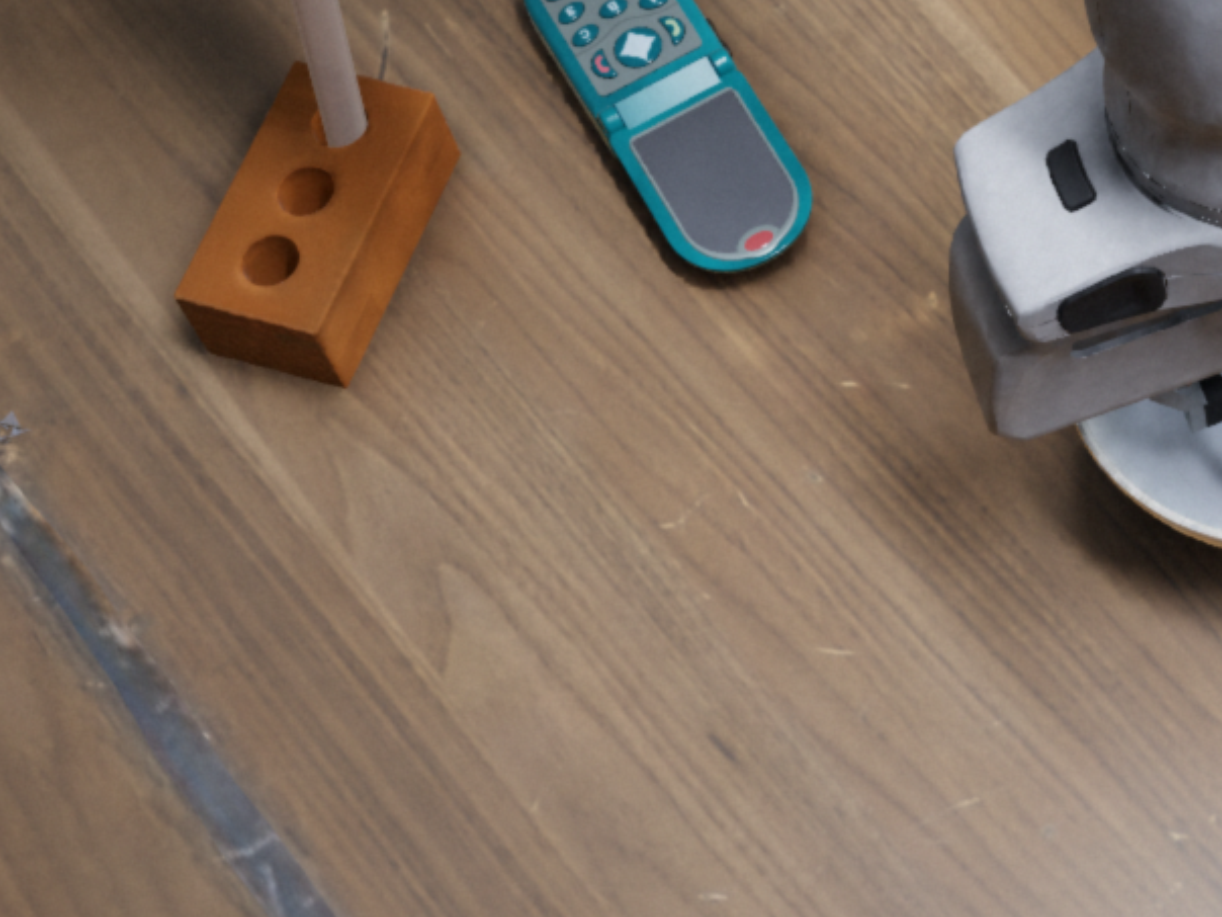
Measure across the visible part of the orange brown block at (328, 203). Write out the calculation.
Real size: about 10.7 cm
Edge pixels: (248, 364), (389, 83)
Apparent size = sqrt((389 - 248)^2 + (364 - 83)^2) = 314 px
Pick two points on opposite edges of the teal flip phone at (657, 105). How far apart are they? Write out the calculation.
Real size: about 5.2 cm
Edge pixels: (602, 140), (732, 59)
Apparent size = sqrt((732 - 602)^2 + (140 - 59)^2) = 153 px
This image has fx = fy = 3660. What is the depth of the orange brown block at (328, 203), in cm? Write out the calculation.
Depth = focal length * real size / apparent size = 3660 * 10.7 / 314 = 124.7 cm
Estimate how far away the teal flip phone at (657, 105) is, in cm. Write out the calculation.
Depth = focal length * real size / apparent size = 3660 * 5.2 / 153 = 124.4 cm
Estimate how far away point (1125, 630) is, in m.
1.162
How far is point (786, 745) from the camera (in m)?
1.155
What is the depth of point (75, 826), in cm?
117.0
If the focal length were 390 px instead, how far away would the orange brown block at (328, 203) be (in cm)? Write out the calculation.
Depth = focal length * real size / apparent size = 390 * 10.7 / 314 = 13.3 cm
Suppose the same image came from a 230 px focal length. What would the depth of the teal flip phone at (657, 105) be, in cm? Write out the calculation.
Depth = focal length * real size / apparent size = 230 * 5.2 / 153 = 7.8 cm
